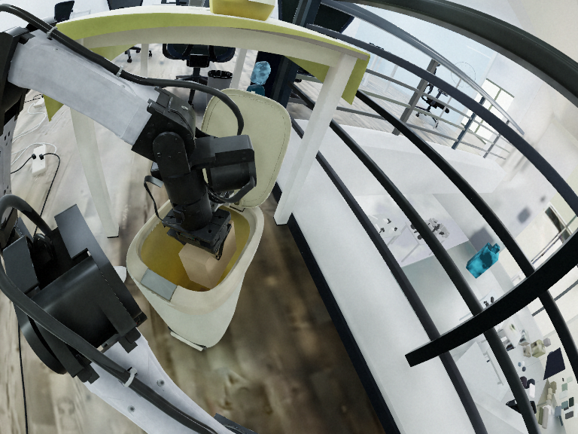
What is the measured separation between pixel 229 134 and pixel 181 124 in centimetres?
25.9

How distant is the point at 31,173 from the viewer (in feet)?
2.633

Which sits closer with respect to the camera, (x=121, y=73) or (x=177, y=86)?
(x=121, y=73)

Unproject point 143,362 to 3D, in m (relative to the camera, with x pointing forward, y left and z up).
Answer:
(0.133, 0.102, -0.101)

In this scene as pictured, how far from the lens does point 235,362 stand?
2.150ft

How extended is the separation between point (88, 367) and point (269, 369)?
2.208ft

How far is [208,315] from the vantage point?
425mm

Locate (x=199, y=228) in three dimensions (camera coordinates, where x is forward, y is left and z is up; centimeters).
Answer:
(36.0, 13.4, -1.8)

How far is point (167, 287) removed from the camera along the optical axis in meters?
0.364

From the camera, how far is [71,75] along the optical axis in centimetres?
14.7

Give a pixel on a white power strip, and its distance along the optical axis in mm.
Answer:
(37,169), 823 mm

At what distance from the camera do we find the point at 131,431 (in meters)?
0.403

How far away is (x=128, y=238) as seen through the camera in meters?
0.823

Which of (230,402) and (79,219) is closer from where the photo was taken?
(79,219)

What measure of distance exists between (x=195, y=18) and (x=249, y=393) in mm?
953

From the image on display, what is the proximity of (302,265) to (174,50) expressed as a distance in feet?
5.340

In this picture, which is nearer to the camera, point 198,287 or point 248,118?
point 248,118

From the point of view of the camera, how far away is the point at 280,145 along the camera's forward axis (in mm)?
464
